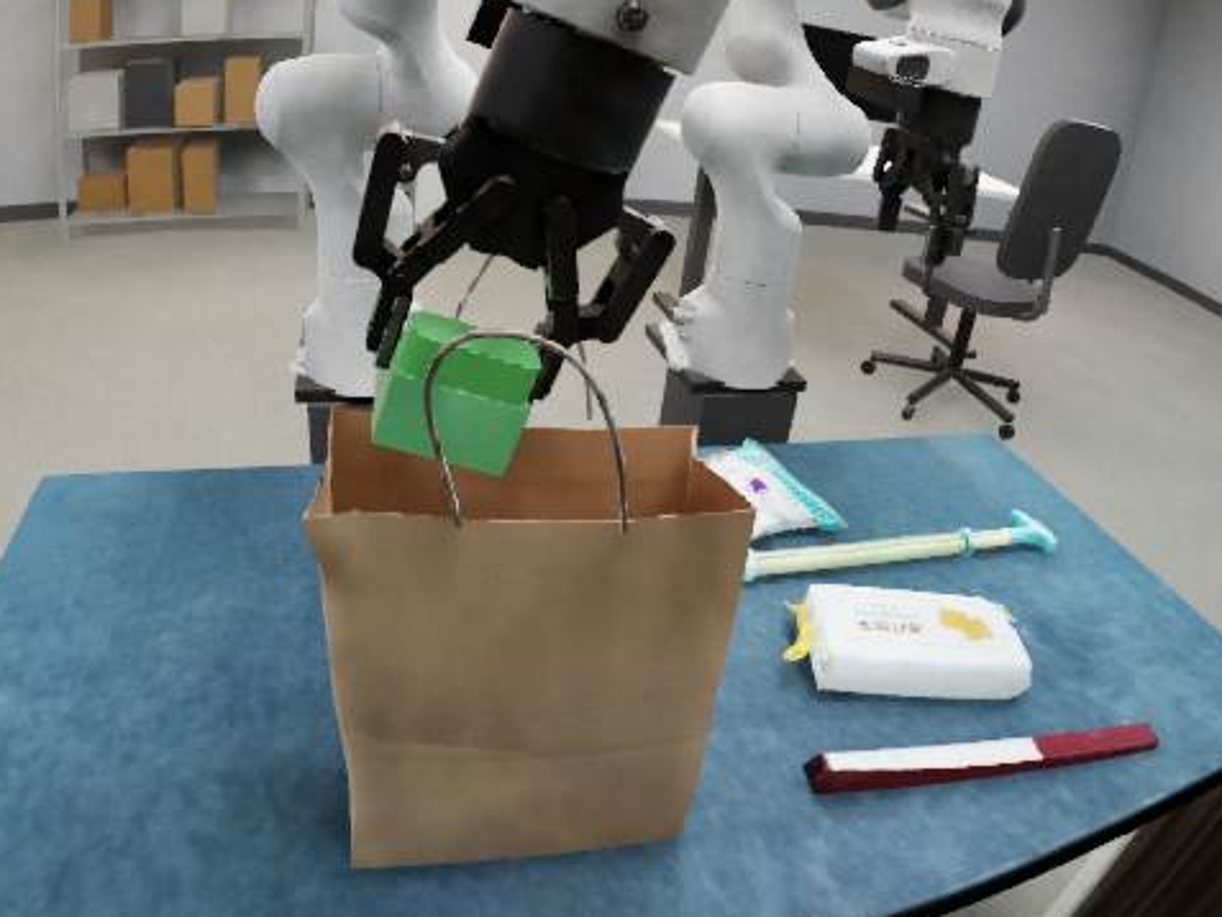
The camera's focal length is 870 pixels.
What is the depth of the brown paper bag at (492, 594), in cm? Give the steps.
Actual size ≈ 20.6 cm
Opposite edges: (325, 616), (747, 563)
Size in pixels = √((747 − 325)² + (616 − 563)²) = 425 px
Distance from the camera = focal length × actual size ÷ size in pixels = 870 × 20.6 ÷ 425 = 42.2 cm
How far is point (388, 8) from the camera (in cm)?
76.9
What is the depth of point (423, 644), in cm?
39.9
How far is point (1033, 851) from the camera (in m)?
0.529
